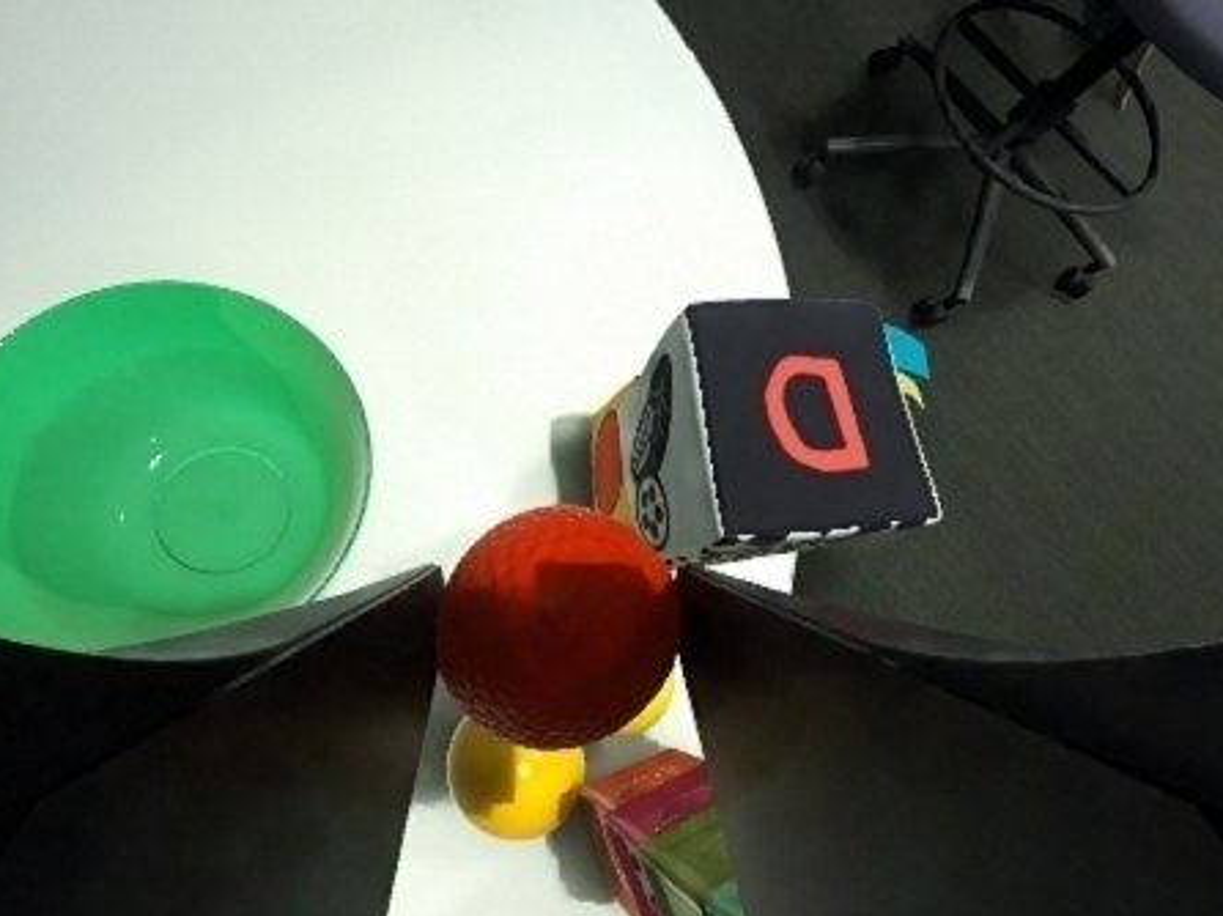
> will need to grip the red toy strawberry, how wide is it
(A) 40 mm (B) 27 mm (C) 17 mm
(A)
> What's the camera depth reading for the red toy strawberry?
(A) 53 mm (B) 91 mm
(B)
